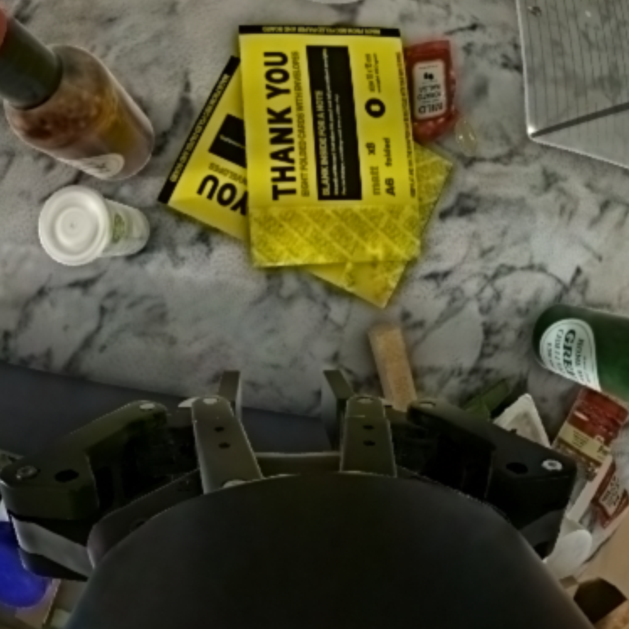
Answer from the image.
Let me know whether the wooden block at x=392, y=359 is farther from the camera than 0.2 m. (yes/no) yes
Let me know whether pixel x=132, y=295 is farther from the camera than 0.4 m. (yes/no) no
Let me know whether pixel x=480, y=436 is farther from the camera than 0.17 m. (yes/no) no
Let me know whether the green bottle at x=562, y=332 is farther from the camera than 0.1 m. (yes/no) yes
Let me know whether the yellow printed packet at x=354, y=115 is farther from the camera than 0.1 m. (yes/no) yes
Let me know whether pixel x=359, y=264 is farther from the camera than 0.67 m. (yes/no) no
